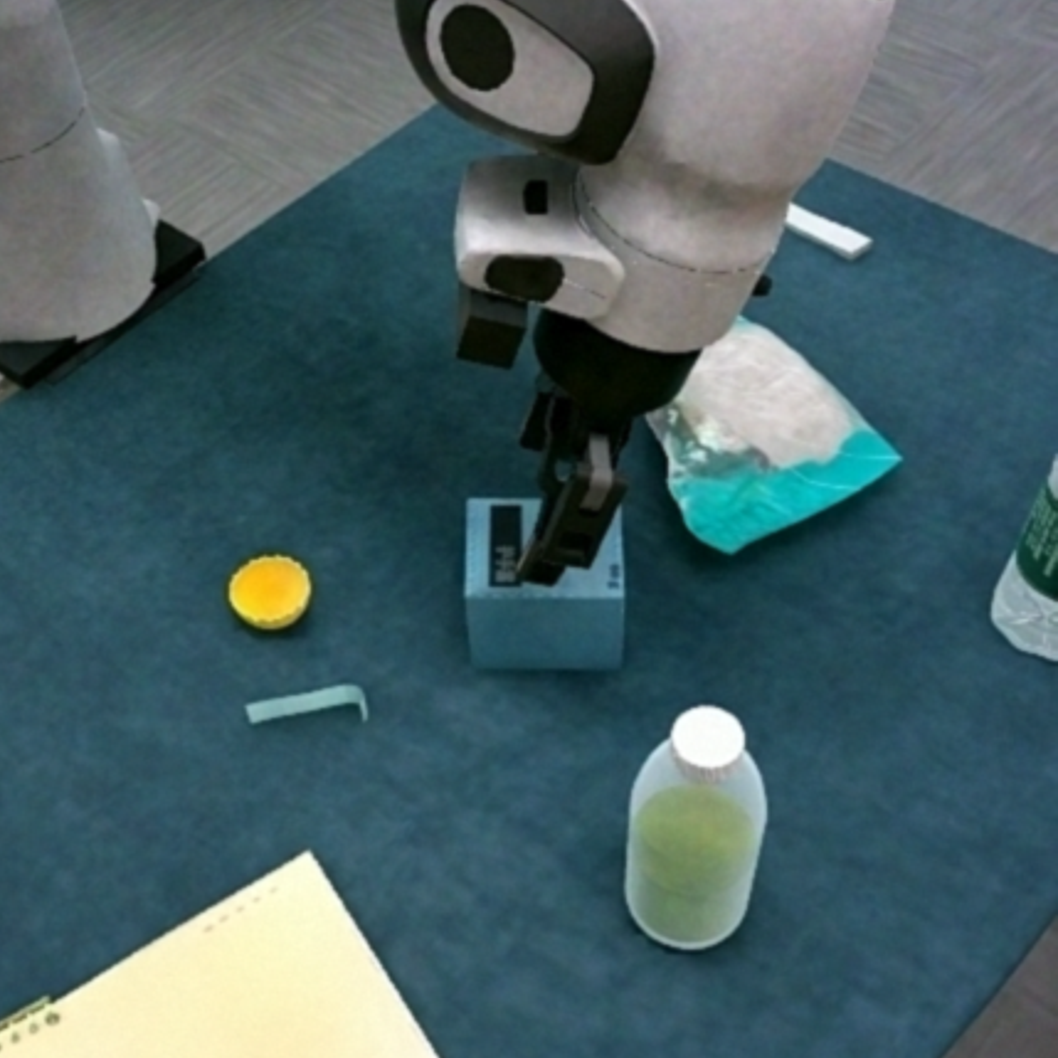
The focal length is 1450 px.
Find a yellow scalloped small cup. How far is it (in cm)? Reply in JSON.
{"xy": [270, 588], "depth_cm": 86.8}
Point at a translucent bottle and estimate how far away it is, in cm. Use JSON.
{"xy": [674, 857], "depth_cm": 63.9}
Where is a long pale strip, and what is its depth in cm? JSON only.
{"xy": [294, 704], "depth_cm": 81.3}
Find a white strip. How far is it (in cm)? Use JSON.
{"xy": [844, 245], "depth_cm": 100.7}
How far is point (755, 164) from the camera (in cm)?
53.5
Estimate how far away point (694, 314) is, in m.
0.60
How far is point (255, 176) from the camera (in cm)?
232.9
